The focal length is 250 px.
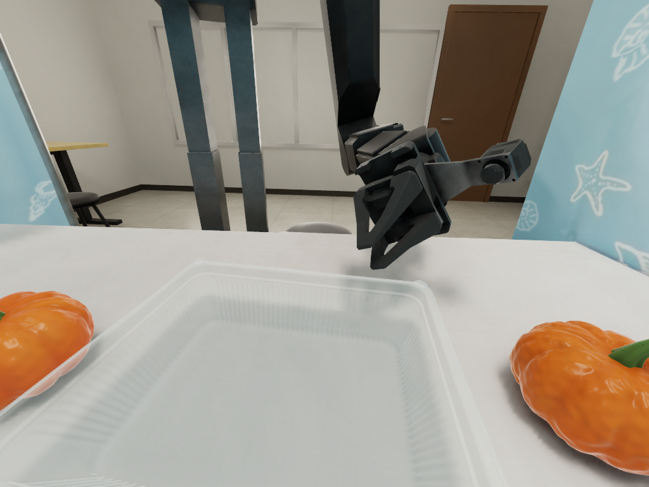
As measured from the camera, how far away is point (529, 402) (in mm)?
161

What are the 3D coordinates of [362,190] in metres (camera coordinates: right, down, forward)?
(0.038, -0.054, 0.255)

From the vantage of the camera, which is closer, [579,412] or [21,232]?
[579,412]

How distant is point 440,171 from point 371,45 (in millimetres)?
317

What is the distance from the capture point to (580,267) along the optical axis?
0.356 metres

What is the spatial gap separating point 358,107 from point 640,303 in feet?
1.686

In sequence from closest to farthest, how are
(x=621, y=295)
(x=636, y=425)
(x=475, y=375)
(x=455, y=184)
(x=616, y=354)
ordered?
(x=636, y=425) → (x=616, y=354) → (x=475, y=375) → (x=455, y=184) → (x=621, y=295)

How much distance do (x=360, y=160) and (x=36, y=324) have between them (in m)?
0.449

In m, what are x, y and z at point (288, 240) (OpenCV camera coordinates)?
(-0.060, -0.005, 0.417)

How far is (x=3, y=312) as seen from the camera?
0.562 ft

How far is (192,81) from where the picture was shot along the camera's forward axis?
44.0 cm

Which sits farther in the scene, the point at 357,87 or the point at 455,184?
the point at 357,87

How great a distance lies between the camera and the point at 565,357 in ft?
0.491

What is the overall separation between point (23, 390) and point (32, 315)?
46 millimetres

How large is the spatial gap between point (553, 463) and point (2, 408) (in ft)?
1.089

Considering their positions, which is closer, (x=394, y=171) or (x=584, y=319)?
(x=394, y=171)

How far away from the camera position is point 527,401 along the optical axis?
0.535ft

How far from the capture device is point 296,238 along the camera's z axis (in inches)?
16.72

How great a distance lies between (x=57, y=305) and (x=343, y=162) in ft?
1.823

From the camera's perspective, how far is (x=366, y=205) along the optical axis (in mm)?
251

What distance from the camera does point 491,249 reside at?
40.4 centimetres

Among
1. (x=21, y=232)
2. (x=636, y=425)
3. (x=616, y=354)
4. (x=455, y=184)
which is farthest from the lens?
(x=21, y=232)

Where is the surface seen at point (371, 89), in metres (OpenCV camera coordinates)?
(0.091, -0.297, 0.485)
